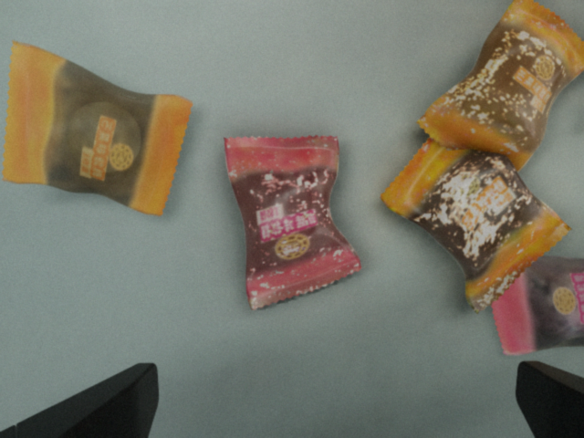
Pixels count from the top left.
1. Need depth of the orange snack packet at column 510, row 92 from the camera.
Around 7.0 inches.
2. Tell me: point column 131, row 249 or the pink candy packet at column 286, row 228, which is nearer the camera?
The pink candy packet at column 286, row 228.
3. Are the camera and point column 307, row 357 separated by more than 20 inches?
No.
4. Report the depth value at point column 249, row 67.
Around 7.9 inches.
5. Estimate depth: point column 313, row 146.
Around 7.7 inches.
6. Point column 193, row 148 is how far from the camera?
Around 8.0 inches.
